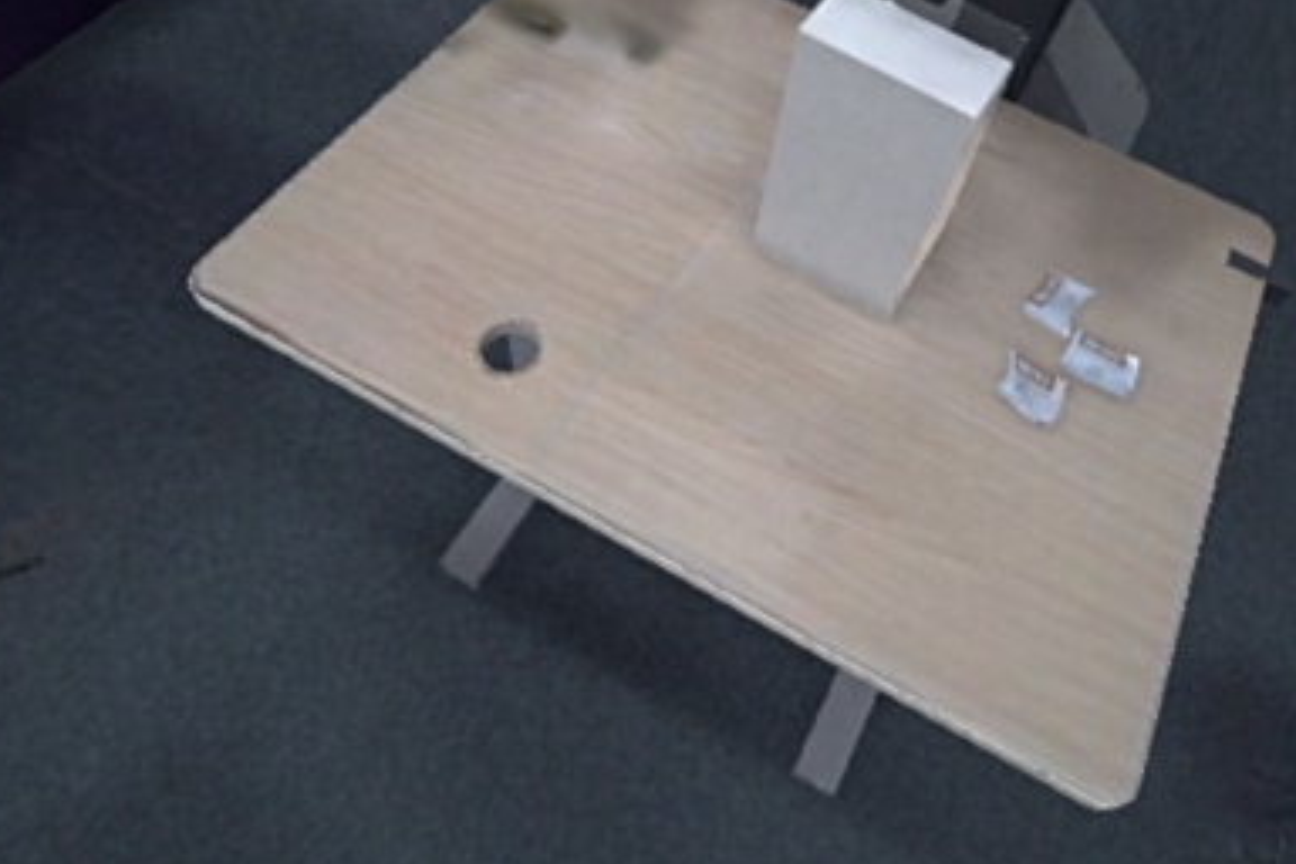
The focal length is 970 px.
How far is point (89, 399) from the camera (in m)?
1.433
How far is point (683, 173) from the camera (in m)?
0.891
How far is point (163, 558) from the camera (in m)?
1.328
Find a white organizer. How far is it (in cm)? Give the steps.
Pixel: (848, 210)
Edges: (783, 94), (965, 178)
Size in the image = √((965 - 783)² + (178 - 94)²) = 200 px
True size ≈ 15.3 cm
Distance from the camera = focal length · true size / size in the image = 970 · 15.3 / 200 = 74.2 cm
